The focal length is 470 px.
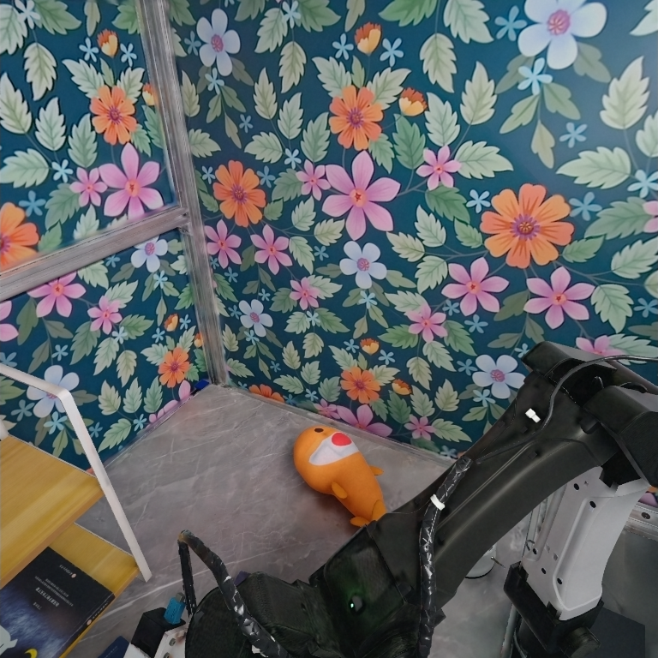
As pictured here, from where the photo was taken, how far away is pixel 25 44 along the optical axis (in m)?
0.633

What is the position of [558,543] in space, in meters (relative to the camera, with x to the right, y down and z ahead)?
(0.216, 0.202, 0.446)

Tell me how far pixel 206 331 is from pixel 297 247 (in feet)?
1.128

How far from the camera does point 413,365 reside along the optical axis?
2.904 ft

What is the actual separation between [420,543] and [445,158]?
1.731ft

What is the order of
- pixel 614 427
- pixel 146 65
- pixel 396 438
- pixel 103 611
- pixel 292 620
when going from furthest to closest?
pixel 396 438, pixel 146 65, pixel 103 611, pixel 292 620, pixel 614 427

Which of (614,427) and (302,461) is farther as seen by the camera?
(302,461)

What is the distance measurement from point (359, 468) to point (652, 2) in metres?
0.692

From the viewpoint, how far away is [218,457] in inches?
35.29

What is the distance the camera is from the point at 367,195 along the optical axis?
2.484ft

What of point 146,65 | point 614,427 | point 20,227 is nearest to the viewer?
point 614,427

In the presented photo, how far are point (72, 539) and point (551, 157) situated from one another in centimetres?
86.6

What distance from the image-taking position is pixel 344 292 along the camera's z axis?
0.875m

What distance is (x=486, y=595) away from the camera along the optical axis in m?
0.660

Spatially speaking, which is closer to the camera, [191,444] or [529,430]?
[529,430]

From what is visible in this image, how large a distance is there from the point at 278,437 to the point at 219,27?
71.8cm

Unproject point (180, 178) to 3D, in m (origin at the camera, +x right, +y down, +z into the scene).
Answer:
(-0.281, -0.285, 0.896)

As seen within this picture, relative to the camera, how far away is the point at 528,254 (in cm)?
68.1

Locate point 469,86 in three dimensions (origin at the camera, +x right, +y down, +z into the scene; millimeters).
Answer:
(181, -313, 611)

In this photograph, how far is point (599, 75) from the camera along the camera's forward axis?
1.777 feet

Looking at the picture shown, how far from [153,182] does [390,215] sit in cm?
44.7

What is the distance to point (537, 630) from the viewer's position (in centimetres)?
49.1

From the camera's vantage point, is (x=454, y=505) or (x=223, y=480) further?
(x=223, y=480)
